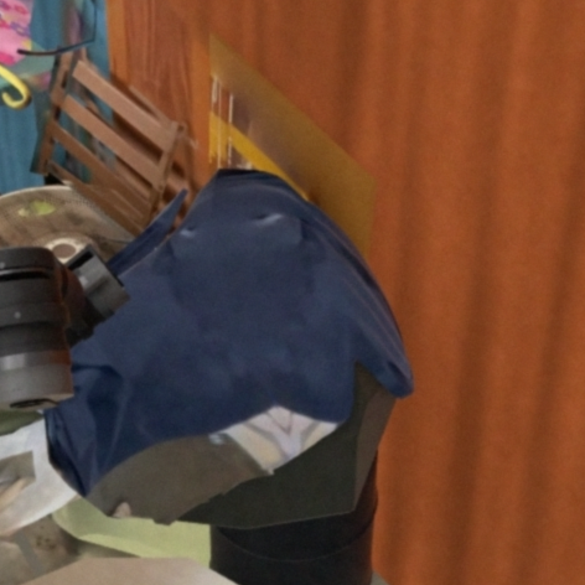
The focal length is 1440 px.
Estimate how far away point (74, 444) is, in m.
2.006
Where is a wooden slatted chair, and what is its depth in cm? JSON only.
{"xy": [139, 160], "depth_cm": 271.8}
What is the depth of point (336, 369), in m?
2.000
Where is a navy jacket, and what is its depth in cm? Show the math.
Position in the image: (212, 387)
Edges: (46, 436), (360, 255)
Apparent span = √((360 - 46)² + (436 - 255)²) = 362 px
True span ≈ 52.1 cm
Depth = focal length × true span / apparent span = 1440 × 52.1 / 362 = 207.2 cm
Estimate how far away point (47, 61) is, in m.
2.926
